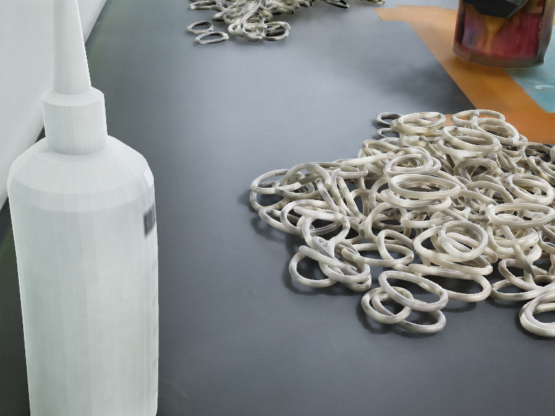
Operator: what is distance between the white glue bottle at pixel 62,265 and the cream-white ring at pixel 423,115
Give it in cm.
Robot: 26.9 centimetres
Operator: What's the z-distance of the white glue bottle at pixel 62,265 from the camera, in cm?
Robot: 23.6 centimetres
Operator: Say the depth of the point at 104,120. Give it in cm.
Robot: 23.7 centimetres
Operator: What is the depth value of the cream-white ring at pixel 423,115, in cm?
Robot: 46.2 centimetres
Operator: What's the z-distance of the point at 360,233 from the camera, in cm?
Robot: 38.8 centimetres
